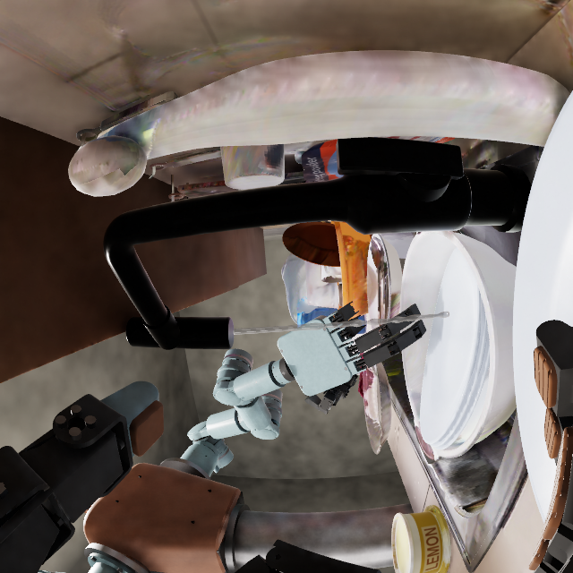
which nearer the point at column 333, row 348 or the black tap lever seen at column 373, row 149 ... The black tap lever seen at column 373, row 149.
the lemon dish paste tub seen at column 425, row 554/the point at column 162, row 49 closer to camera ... The point at column 162, row 49.
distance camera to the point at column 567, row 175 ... 9.0 cm.
